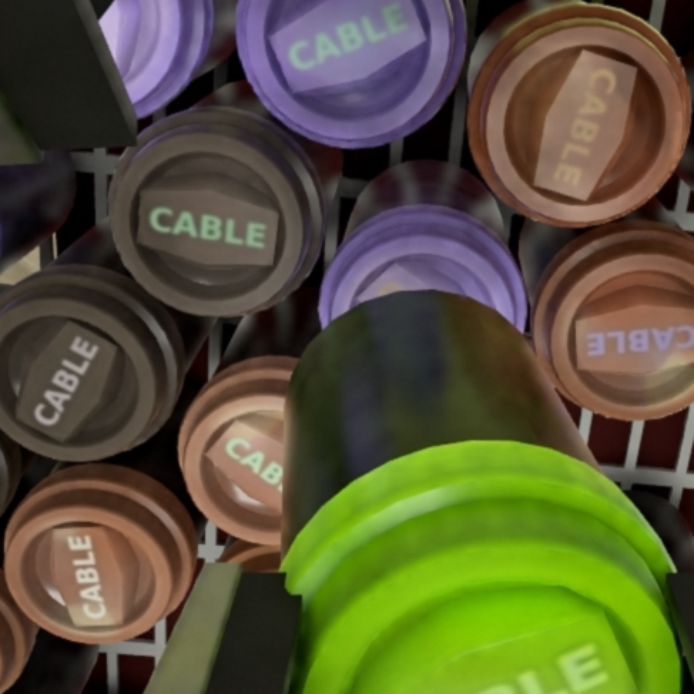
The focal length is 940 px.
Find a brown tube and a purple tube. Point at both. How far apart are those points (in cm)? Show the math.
Brown tube: at (556, 86), depth ≈ 20.6 cm
Purple tube: at (332, 76), depth ≈ 20.4 cm
Difference across the image ≈ 4.9 cm
Depth difference = 20.6 - 20.4 = 0.2 cm
Distance = sqrt(difference across the image^2 + depth difference^2) = sqrt(4.9^2 + 0.2^2) = 4.9 cm
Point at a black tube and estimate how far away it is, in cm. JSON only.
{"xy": [218, 248], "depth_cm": 21.7}
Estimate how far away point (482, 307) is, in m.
0.163
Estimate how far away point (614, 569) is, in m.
0.101
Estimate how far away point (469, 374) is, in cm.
13.2
